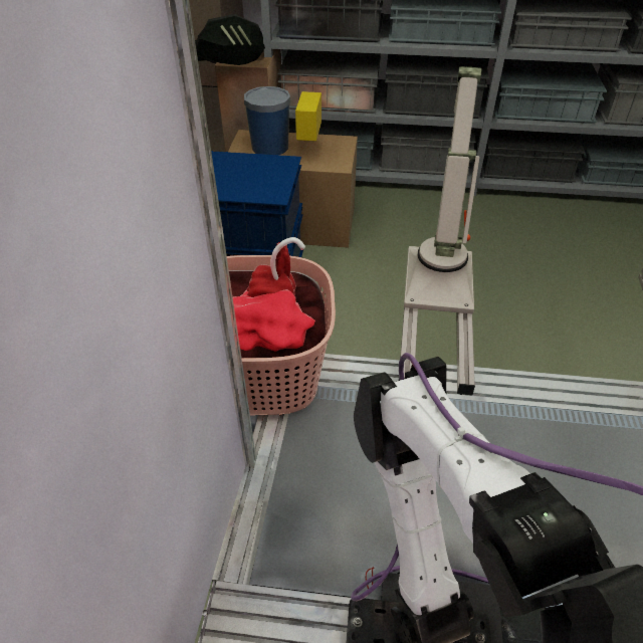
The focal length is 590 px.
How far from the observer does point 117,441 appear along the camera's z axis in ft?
1.78

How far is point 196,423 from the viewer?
764 mm

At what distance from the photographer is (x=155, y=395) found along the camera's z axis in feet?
2.04

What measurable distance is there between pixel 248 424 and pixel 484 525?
575 millimetres

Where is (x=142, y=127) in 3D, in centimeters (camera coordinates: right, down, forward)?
(-15.9, -17.2, 52.4)

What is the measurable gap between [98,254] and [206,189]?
219 millimetres

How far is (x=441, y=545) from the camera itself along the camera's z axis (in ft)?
2.32

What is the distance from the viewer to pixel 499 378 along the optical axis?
120.7 centimetres

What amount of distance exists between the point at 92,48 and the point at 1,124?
0.12m

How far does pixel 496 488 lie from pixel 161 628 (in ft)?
1.53

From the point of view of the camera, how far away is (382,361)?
124.1 centimetres

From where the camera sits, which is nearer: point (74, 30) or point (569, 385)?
point (74, 30)

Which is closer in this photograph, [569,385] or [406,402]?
[406,402]

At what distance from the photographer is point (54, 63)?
0.39m

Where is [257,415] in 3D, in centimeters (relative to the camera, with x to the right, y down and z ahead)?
(-12.3, 18.1, 114.4)

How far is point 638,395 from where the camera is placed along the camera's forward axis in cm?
117.5

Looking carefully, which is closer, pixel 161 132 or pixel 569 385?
pixel 161 132
